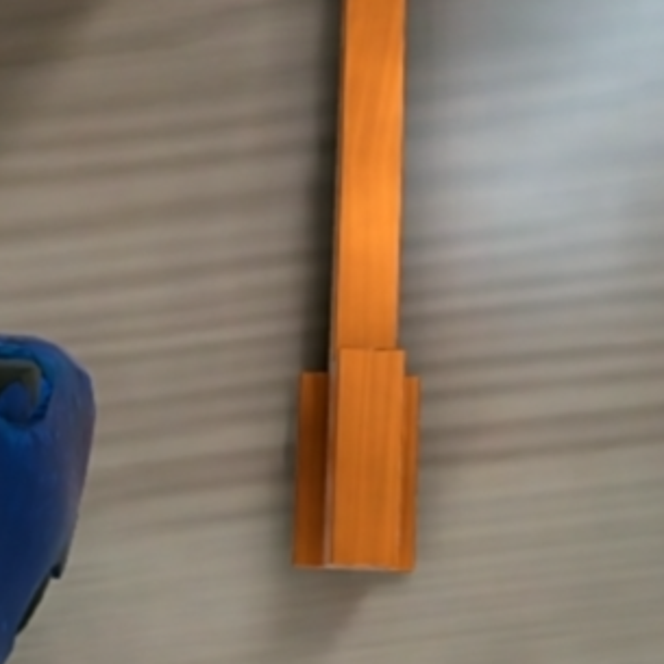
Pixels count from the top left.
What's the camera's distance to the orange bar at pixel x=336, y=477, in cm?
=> 15 cm.
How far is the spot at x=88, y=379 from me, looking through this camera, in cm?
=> 12 cm.
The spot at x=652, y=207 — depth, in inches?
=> 7 in.
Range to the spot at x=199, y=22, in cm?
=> 19 cm.
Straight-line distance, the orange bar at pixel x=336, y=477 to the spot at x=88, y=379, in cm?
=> 5 cm.
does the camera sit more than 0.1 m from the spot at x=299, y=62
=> Yes.
